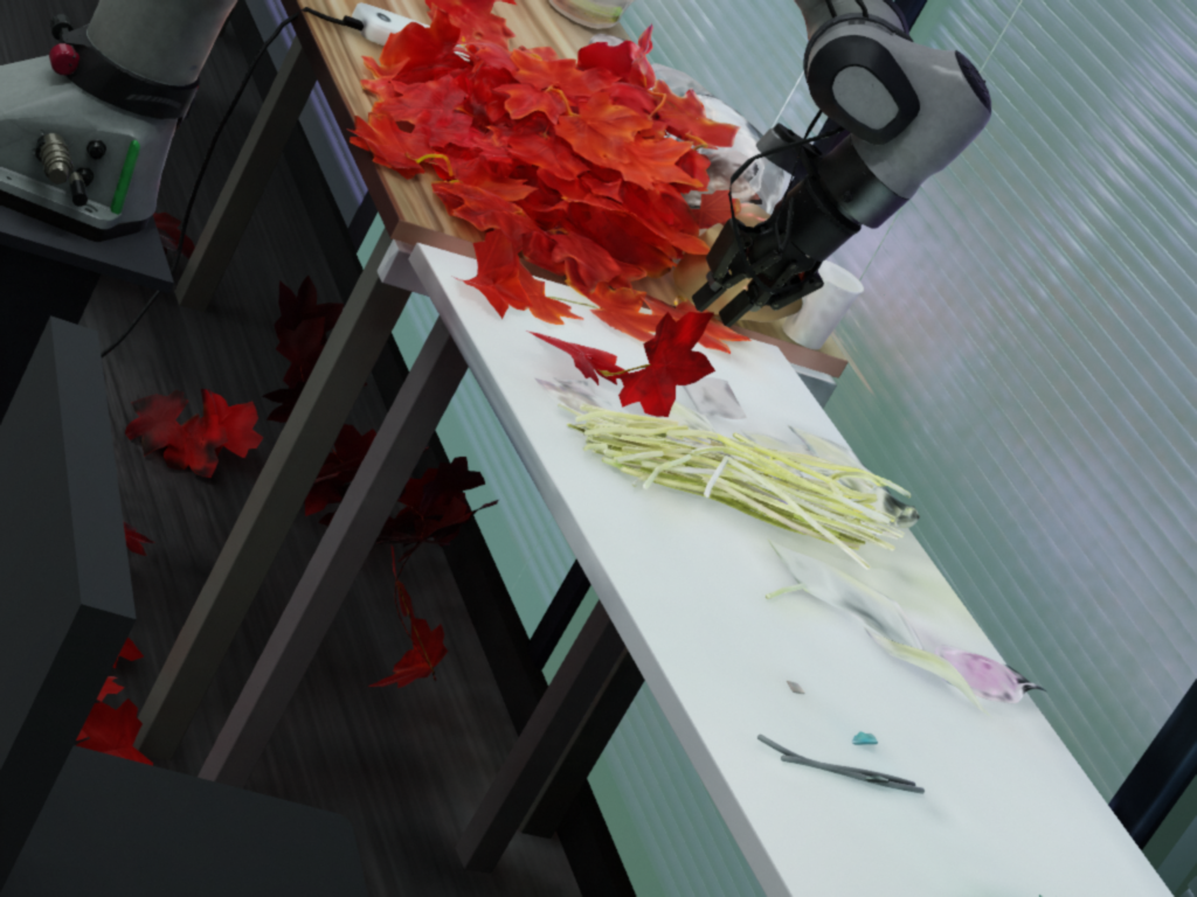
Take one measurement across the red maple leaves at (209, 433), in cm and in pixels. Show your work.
Actual size ≈ 17.8 cm
Edge pixels: (138, 415), (256, 446)
Size in the image = √((256 − 138)² + (446 − 415)²) = 122 px
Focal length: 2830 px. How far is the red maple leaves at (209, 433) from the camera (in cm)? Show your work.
Distance from the camera = focal length × actual size / size in the image = 2830 × 17.8 / 122 = 412.9 cm
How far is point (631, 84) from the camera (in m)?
3.405
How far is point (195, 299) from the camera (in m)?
4.401
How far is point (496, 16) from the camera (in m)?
3.739
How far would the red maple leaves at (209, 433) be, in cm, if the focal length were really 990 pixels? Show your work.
Distance from the camera = focal length × actual size / size in the image = 990 × 17.8 / 122 = 144.4 cm
